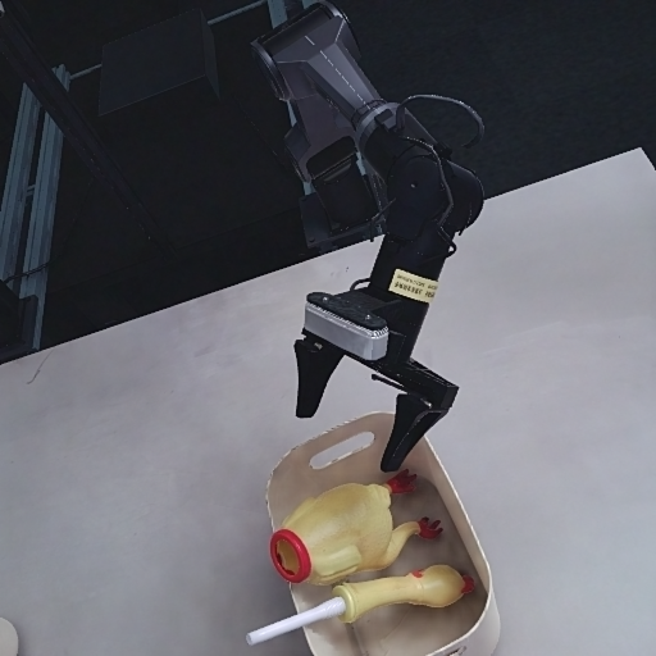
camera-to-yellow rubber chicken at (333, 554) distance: 71.4 cm
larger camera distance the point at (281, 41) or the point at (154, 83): The point at (154, 83)
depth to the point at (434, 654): 64.8 cm
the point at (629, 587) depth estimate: 76.7 cm
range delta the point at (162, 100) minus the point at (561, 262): 46.1 cm
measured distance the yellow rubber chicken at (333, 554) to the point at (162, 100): 106.0 cm
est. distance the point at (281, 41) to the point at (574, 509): 58.1 cm
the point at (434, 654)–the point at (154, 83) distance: 121.2 cm
